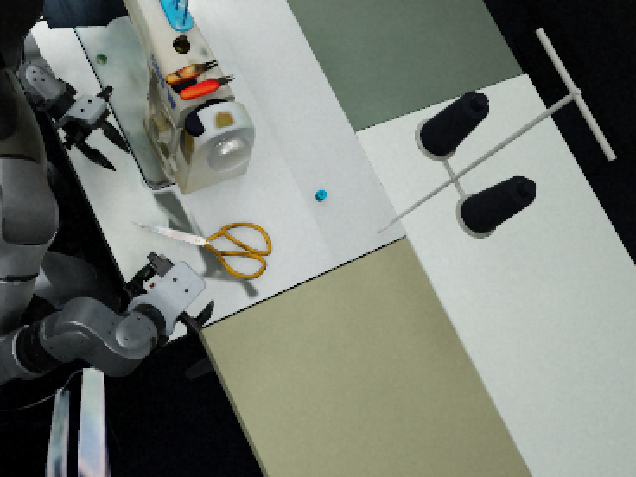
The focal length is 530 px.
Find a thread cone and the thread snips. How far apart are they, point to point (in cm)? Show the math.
Thread cone: at (438, 127), depth ~ 81.3 cm
Thread snips: at (190, 75), depth ~ 80.7 cm
Difference across the image ~ 38.4 cm
Depth difference = 81.3 - 80.7 = 0.6 cm
Straight-line distance = sqrt(difference across the image**2 + depth difference**2) = sqrt(38.4**2 + 0.6**2) = 38.4 cm
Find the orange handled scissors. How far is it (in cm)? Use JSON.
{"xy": [204, 241], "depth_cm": 99.4}
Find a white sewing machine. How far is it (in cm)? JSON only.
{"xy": [133, 47], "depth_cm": 106.0}
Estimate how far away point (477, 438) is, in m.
1.06
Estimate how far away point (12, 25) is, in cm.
48.8
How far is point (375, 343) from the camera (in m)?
1.05
